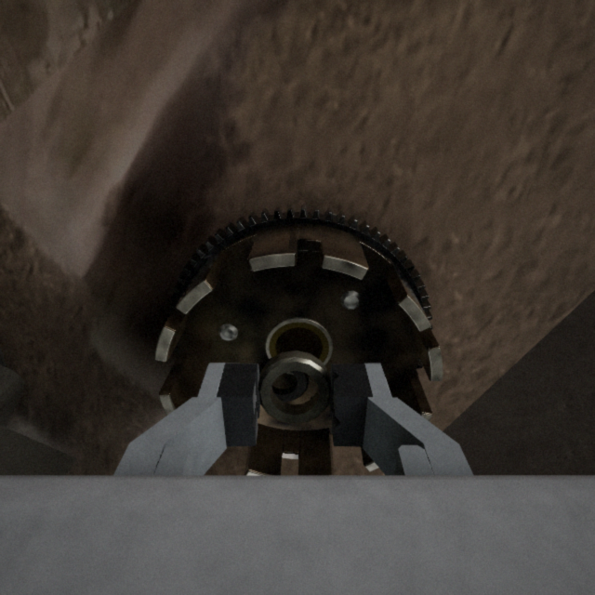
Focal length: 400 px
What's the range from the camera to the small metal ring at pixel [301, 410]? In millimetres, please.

125 mm

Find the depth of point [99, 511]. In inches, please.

2.5 in

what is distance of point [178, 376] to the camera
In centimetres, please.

16.1 cm

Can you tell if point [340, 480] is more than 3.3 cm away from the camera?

yes

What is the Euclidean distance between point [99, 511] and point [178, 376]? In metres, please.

0.098 m

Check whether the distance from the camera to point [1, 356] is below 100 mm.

no

